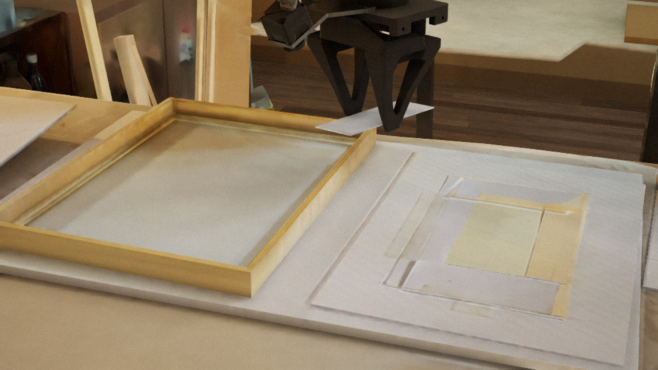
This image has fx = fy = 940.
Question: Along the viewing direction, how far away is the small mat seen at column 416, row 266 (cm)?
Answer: 64.4 centimetres

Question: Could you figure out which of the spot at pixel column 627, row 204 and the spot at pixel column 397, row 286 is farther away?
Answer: the spot at pixel column 627, row 204

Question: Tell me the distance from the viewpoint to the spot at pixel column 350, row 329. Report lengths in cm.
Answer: 57.9 centimetres

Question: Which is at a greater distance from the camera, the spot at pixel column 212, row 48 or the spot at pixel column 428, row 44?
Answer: the spot at pixel column 212, row 48

